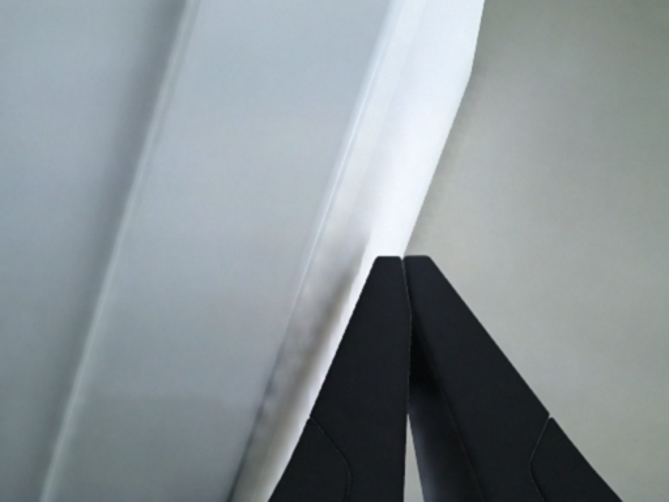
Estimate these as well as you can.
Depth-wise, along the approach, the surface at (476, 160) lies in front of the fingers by 16.6 centimeters.
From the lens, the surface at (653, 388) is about 27.8 centimeters away.
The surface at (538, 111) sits 20.8 centimeters from the gripper's fingertips.
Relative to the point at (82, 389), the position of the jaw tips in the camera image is higher.
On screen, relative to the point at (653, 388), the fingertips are higher.
